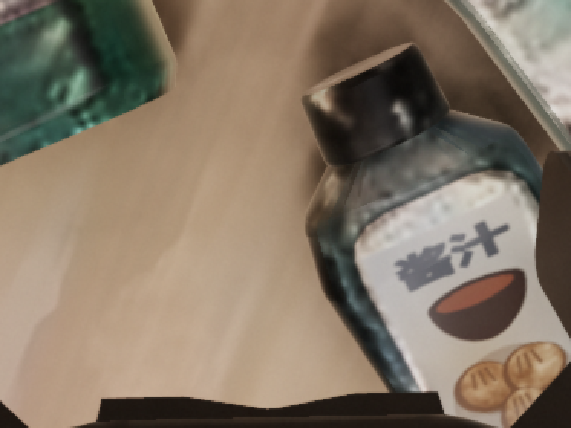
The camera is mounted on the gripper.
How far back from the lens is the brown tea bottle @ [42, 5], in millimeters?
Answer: ~215 millimeters
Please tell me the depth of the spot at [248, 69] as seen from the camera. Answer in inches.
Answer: ~11.1 inches
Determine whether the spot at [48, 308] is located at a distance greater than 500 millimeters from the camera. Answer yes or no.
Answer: no
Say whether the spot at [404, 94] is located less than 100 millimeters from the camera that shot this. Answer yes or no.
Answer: no
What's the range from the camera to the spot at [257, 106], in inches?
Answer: ~11.1 inches
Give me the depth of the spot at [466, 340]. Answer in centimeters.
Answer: ~25.5 centimeters
